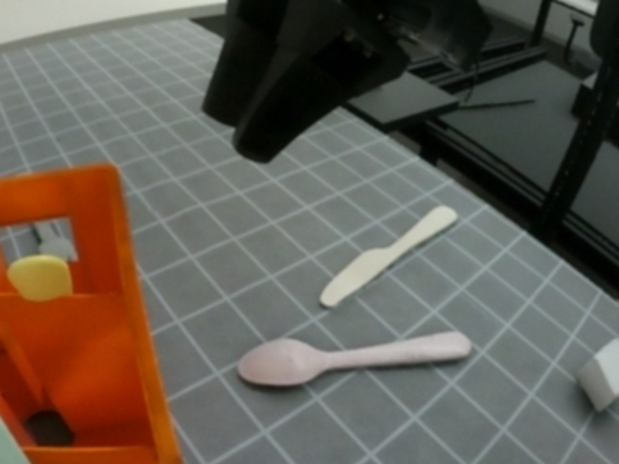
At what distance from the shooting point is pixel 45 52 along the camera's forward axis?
2.020ft

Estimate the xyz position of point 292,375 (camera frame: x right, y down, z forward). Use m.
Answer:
(-0.009, 0.085, 0.271)

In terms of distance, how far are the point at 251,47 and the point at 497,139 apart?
23.69 inches

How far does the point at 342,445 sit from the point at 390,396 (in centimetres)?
4.6

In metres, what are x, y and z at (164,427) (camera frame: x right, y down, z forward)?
(-0.038, 0.054, 0.116)

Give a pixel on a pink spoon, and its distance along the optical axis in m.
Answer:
(255,367), 0.274 m

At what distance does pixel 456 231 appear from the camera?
16.31 inches

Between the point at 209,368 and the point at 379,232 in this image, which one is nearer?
the point at 209,368

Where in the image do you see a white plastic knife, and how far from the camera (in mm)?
(340, 286), 340 mm

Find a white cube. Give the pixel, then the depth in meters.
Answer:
[609,364], 0.280 meters

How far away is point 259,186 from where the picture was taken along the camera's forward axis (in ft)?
1.389

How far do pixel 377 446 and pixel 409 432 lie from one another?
23 millimetres

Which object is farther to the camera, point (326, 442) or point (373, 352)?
point (373, 352)

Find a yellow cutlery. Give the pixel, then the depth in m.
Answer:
[39, 278], 0.133 m

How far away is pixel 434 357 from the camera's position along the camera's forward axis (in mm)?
300

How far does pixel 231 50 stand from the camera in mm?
188

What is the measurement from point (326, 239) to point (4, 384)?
0.259 metres

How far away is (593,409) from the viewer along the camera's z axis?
0.931ft

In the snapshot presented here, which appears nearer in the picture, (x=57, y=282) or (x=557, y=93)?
(x=57, y=282)

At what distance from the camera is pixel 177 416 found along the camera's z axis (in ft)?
0.814

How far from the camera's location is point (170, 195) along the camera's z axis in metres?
0.393
